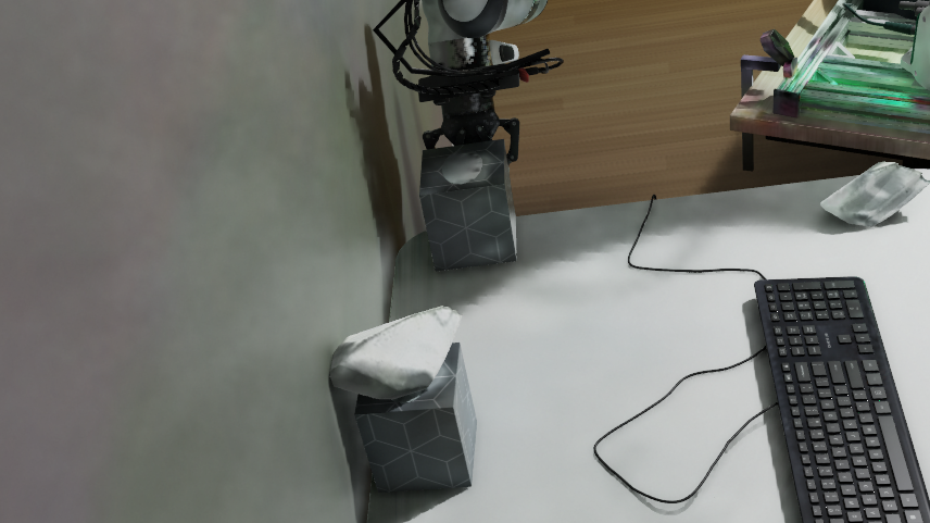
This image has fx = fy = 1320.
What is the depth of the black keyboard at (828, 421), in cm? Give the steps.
Real size ≈ 13.9 cm
Opposite edges: (783, 431), (901, 406)
Apparent size = √((901 - 783)² + (431 - 406)²) = 121 px
Depth = focal length · real size / apparent size = 1320 · 13.9 / 121 = 151.6 cm
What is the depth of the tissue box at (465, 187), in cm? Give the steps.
Real size ≈ 17.1 cm
Opposite edges: (459, 144), (476, 266)
Apparent size = √((476 - 459)² + (266 - 144)²) = 123 px
Depth = focal length · real size / apparent size = 1320 · 17.1 / 123 = 183.5 cm
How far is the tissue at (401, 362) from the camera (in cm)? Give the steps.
Real size ≈ 8.3 cm
Opposite edges: (388, 322), (412, 393)
Apparent size = √((412 - 388)² + (393 - 322)²) = 75 px
Depth = focal length · real size / apparent size = 1320 · 8.3 / 75 = 146.1 cm
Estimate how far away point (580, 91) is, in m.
3.530
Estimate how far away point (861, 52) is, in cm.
207.9
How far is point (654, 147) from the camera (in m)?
3.275
